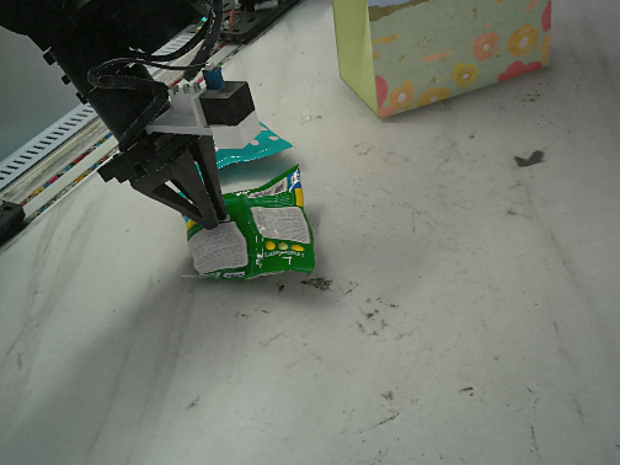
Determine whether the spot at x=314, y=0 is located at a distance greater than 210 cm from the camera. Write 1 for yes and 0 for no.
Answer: 0
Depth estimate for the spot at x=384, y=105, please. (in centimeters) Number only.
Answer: 93.1
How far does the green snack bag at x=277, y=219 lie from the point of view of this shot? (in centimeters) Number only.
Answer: 77.0
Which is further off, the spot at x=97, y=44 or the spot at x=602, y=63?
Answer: spot at x=602, y=63
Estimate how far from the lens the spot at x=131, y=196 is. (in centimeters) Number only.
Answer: 89.5
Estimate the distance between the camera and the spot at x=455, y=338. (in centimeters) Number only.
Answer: 66.5
